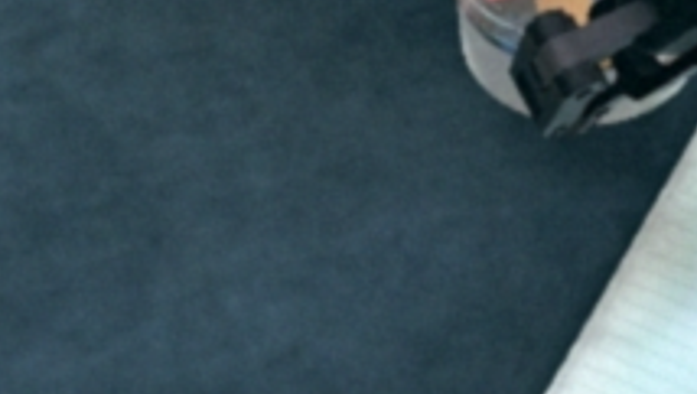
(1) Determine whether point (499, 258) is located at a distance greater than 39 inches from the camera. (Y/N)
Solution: N
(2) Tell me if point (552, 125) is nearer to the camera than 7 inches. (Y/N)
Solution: N
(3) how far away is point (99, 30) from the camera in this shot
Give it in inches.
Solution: approximately 22.4 inches
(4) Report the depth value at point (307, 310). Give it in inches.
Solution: approximately 18.9 inches
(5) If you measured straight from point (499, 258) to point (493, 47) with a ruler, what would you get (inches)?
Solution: approximately 3.8 inches
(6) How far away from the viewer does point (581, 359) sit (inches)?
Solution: approximately 17.6 inches
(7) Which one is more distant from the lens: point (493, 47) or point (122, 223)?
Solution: point (122, 223)
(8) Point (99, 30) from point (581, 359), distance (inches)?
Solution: approximately 11.2 inches
